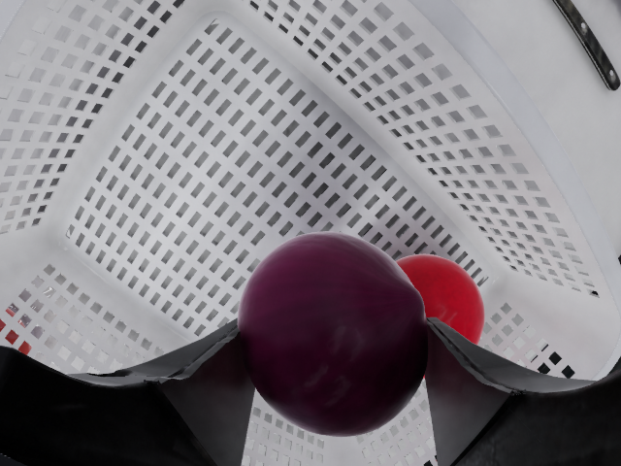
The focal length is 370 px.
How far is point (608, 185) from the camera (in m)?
0.258
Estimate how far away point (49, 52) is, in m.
0.158
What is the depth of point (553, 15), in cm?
19.7
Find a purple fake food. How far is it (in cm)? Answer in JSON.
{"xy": [369, 333], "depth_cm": 10.7}
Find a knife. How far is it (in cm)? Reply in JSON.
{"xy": [566, 9], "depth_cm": 18.8}
